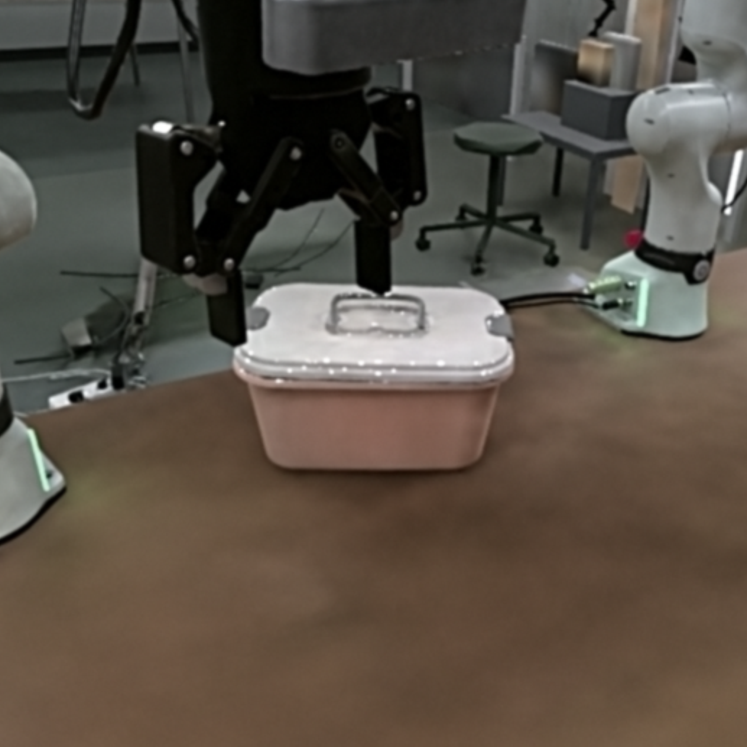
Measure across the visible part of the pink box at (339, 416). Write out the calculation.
Physical span ≈ 27.8 cm
Edge pixels: (255, 414), (489, 420)
Span in the image = √((489 − 255)² + (420 − 414)²) = 234 px
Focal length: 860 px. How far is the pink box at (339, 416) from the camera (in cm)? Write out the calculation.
Distance = focal length × physical span / span in the image = 860 × 27.8 / 234 = 102.2 cm
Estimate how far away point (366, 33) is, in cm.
29.5
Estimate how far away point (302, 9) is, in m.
0.276
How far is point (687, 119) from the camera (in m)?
1.226
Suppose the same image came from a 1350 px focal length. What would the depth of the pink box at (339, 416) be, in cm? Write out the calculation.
Distance = focal length × physical span / span in the image = 1350 × 27.8 / 234 = 160.4 cm
